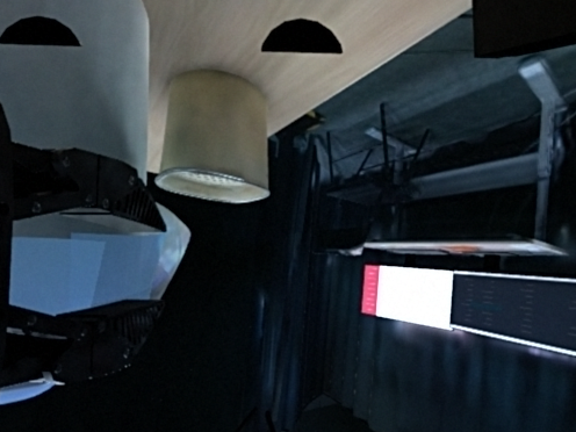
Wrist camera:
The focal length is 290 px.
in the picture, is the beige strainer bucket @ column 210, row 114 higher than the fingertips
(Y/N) Y.
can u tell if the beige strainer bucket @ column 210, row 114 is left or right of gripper The side of the gripper that the beige strainer bucket @ column 210, row 114 is on is the right.
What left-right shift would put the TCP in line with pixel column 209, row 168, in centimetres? Centering the tool tip on pixel column 209, row 168 calls for a sideways translation of 1.1 centimetres to the right.
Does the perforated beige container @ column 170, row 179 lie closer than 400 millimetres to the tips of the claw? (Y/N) Y
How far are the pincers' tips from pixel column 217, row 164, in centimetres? The gap from the gripper tips to pixel column 217, row 164 is around 18.1 centimetres.
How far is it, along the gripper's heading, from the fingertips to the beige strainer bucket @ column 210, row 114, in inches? For the fingertips to be even with the beige strainer bucket @ column 210, row 114, the arm must advance 5.2 inches.
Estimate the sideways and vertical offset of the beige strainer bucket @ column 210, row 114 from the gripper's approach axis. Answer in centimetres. To center the beige strainer bucket @ column 210, row 114 on the tool axis, the gripper moves 1.1 centimetres to the right and 17.9 centimetres up.
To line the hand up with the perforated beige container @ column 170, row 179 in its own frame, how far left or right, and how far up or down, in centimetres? In the gripper frame, pointing the fingers straight at the perforated beige container @ column 170, row 179 calls for a shift of 7.1 centimetres to the left and 13.1 centimetres up.
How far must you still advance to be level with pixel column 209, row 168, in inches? Ignoring sideways offset, pixel column 209, row 168 is ahead of the fingertips along the gripper's axis by 5.1 inches.
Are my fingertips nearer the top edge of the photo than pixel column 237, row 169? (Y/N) N.
